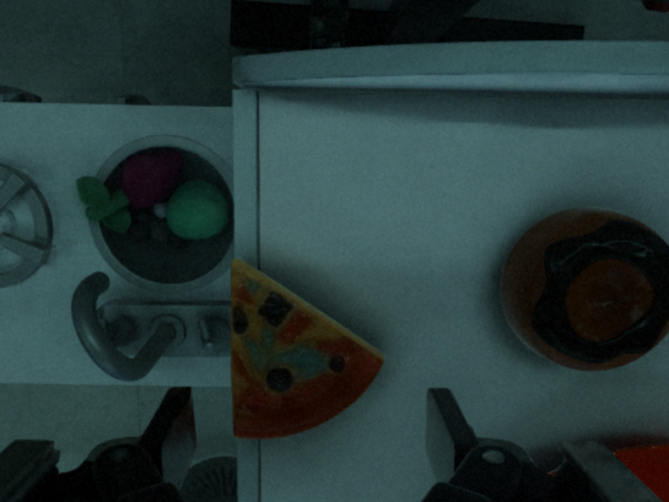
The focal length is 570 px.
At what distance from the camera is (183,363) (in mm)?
621

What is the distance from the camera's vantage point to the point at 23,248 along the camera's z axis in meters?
0.569

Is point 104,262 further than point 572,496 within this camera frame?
Yes

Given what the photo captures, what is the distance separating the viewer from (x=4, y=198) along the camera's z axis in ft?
1.835

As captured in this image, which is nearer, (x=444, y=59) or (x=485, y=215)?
(x=444, y=59)

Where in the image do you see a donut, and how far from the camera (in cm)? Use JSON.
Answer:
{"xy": [573, 316], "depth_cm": 20.4}

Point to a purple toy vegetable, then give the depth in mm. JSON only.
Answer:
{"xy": [161, 173], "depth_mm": 577}

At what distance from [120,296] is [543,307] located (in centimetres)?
50.3

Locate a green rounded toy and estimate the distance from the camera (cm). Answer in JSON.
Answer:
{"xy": [194, 212], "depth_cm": 58.1}

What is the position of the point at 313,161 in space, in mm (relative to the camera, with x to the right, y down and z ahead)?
(-8, -33, 215)

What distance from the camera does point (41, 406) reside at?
109.9 centimetres

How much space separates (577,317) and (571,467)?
8.9cm

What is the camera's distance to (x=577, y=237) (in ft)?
0.654

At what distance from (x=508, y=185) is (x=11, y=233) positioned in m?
0.531

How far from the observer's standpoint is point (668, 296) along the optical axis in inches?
7.89

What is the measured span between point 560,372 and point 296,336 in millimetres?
109

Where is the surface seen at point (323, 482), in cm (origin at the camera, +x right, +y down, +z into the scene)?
(-0.5, 9.7, 24.0)

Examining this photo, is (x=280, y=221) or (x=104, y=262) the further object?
(x=104, y=262)

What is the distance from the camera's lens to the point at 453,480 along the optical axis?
0.395 ft

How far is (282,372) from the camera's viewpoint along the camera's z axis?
0.210 m

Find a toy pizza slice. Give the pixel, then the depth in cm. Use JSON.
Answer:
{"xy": [300, 378], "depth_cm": 21.4}
